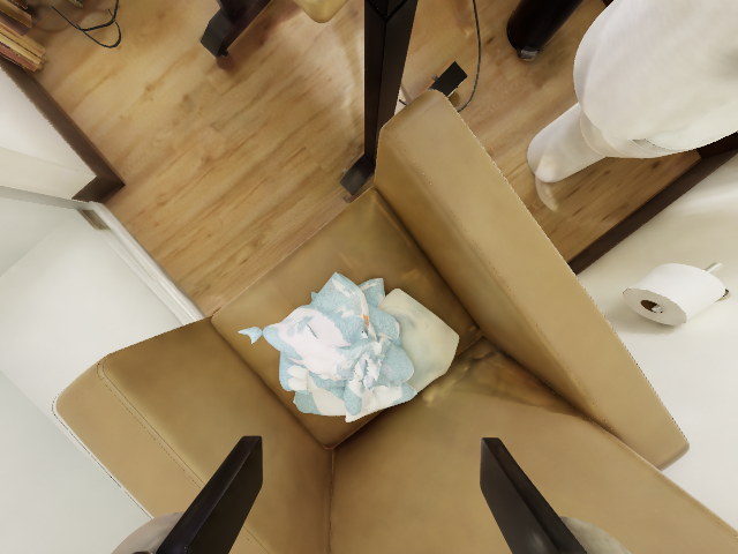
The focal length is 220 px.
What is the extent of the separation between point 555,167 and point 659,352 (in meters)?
0.77

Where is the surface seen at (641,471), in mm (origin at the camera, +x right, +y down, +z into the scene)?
(368, 262, 294)

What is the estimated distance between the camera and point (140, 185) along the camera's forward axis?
0.96m

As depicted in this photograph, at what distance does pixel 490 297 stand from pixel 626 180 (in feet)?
4.10

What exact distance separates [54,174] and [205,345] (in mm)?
925

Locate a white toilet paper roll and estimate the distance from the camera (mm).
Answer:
[668, 289], 517 mm

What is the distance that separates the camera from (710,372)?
0.44 metres

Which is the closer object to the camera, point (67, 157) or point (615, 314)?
point (615, 314)

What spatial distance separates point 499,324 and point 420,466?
12.93 inches

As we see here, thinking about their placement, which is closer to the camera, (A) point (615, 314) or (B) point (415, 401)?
(B) point (415, 401)

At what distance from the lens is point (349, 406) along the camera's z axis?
17.17 inches

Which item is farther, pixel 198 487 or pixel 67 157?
pixel 67 157

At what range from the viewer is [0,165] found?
2.176 ft

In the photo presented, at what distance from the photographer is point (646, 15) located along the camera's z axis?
42.6 centimetres

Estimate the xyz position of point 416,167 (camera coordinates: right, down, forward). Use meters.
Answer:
(0.068, -0.156, 0.312)

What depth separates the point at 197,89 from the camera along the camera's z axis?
3.065ft

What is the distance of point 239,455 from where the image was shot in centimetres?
7.6

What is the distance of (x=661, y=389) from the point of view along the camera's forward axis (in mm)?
470
